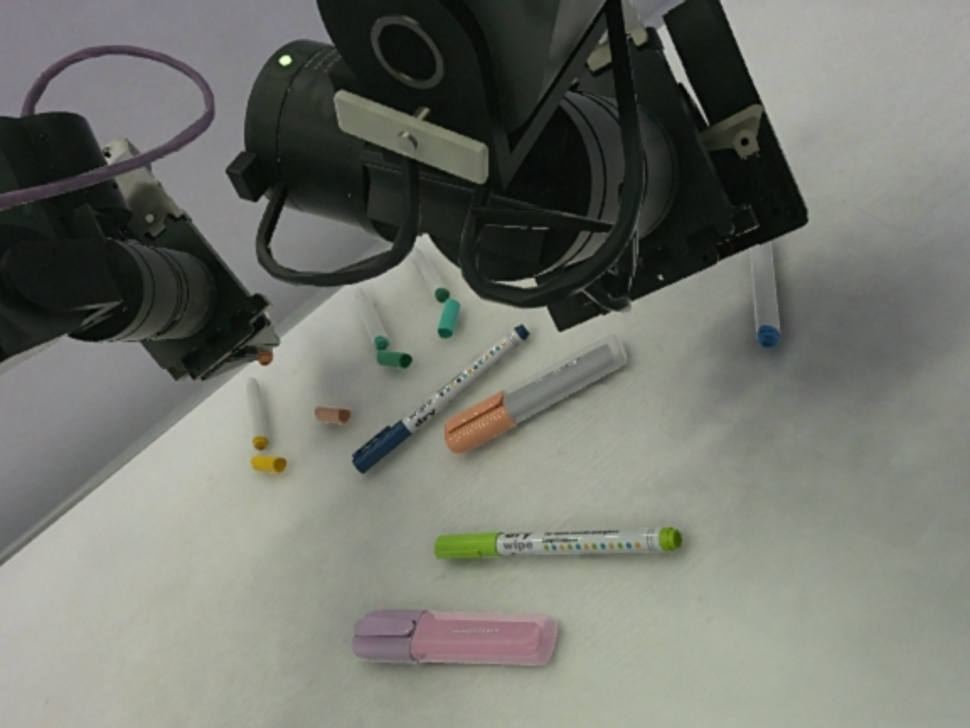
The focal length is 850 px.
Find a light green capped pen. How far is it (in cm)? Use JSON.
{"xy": [645, 545], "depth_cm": 38.6}
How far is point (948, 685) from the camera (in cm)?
28.8
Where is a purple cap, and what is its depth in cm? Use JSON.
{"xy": [383, 642], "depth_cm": 42.8}
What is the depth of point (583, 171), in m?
0.23
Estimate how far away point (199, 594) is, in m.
0.58
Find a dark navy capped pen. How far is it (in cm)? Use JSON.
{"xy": [465, 380], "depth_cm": 55.7}
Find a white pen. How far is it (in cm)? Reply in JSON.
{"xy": [767, 283], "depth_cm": 45.3}
